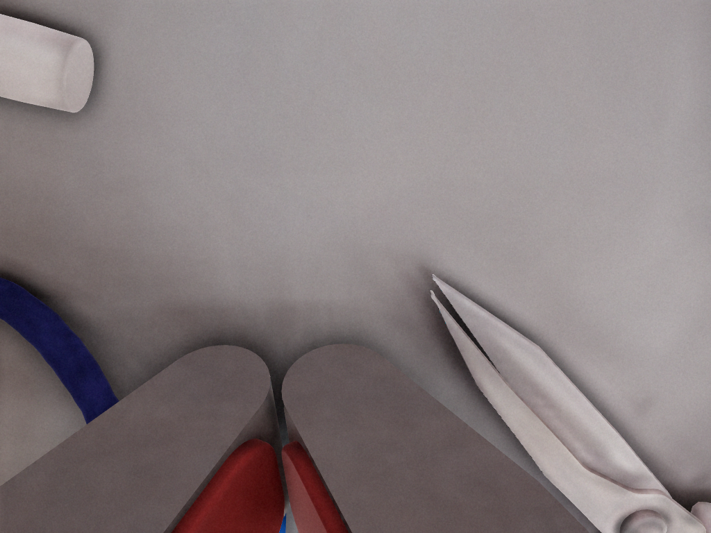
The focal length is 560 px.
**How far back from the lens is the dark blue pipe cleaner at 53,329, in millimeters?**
104 mm

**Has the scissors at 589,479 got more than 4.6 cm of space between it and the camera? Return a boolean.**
true

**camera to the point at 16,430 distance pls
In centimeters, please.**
12.1 cm

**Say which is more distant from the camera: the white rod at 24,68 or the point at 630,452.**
the point at 630,452

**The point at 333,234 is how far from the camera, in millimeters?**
106 mm

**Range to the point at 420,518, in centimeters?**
7.3 cm

